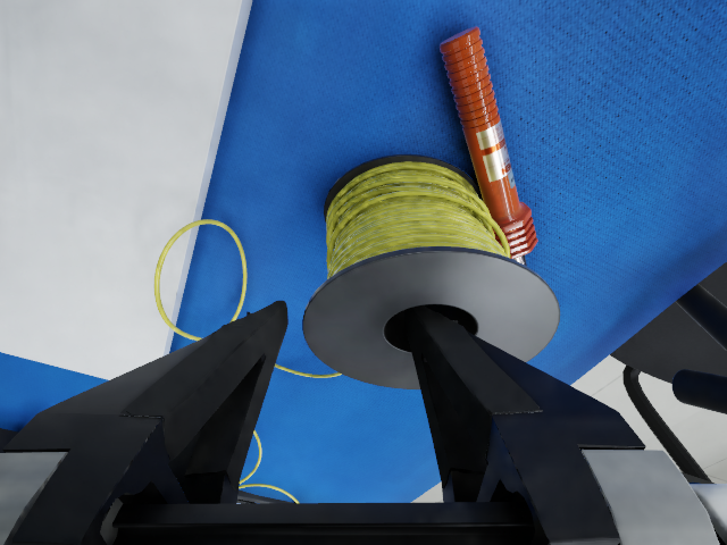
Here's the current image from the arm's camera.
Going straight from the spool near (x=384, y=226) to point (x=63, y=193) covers 17.2cm.
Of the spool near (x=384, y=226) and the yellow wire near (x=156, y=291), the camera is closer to the spool.
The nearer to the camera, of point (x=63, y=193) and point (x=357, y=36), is point (x=357, y=36).
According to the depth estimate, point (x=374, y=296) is 11.9cm from the camera.
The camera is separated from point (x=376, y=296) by 11.9cm.
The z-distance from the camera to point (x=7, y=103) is 16.2cm.
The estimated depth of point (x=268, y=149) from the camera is 18.9cm.
